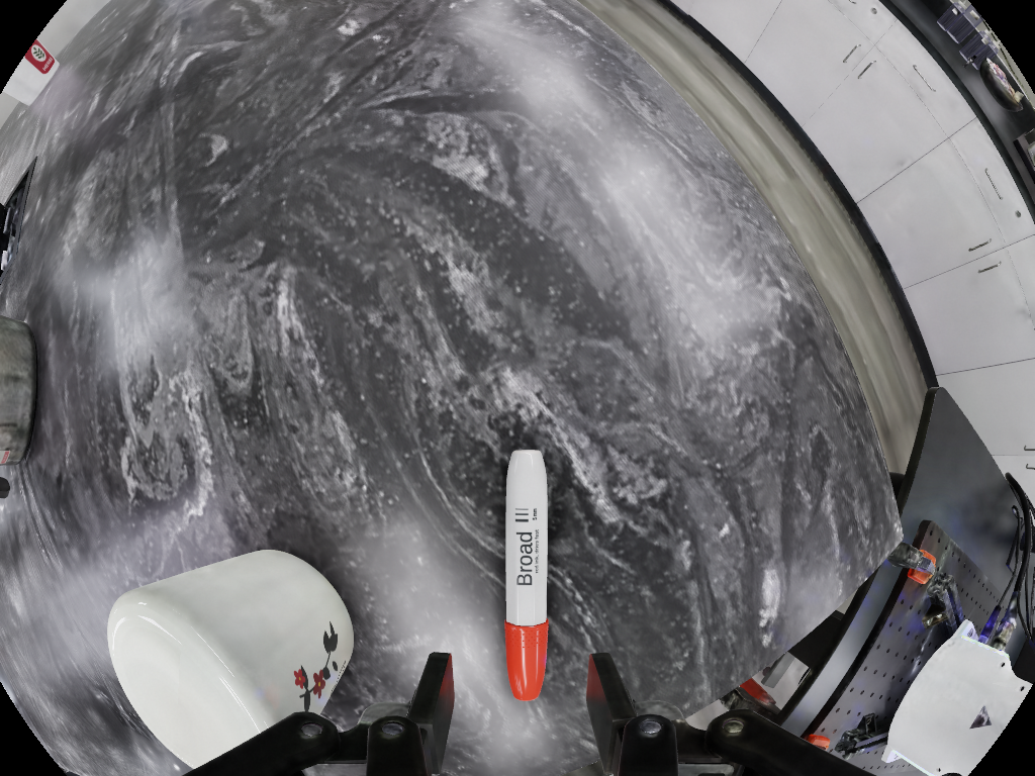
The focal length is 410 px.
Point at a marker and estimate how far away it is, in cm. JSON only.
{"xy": [522, 539], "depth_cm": 18.4}
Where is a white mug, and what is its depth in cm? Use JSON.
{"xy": [251, 662], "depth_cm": 10.1}
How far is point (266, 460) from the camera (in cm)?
20.0
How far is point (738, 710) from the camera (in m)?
0.06
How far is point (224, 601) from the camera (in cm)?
11.7
